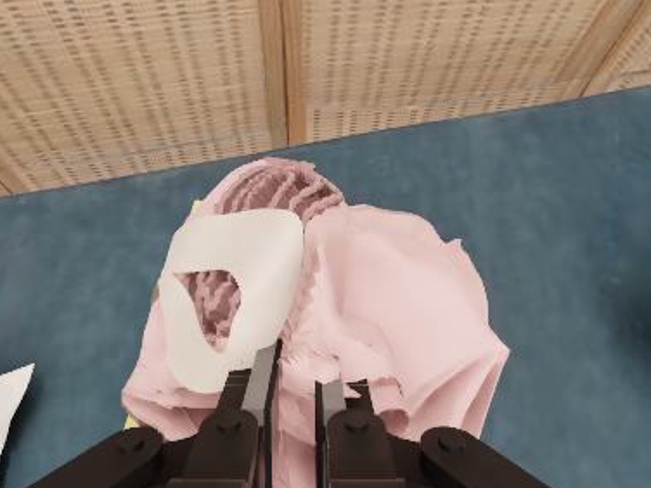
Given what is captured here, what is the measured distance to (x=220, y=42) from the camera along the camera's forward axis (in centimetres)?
63.7

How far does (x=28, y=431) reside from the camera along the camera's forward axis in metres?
0.273

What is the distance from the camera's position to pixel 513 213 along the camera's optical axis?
33.8 cm

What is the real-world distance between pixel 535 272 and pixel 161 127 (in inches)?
24.87

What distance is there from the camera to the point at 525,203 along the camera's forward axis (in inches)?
13.45

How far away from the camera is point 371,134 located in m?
0.358

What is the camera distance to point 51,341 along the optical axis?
29.1 cm

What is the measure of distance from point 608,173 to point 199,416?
0.324 meters

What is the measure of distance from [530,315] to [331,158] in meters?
0.163

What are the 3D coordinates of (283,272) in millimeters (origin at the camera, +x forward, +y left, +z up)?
(147, 13, -7)

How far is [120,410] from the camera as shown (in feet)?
0.917

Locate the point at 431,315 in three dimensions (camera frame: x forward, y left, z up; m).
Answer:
(0.170, -0.035, -0.022)

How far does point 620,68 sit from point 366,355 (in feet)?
2.742

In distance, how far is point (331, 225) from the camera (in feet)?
0.540

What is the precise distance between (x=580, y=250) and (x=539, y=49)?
0.549 m

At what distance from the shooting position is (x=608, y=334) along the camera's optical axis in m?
0.310

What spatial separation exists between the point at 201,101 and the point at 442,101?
412mm

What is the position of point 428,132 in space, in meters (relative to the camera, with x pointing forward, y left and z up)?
(0.361, -0.076, 0.086)
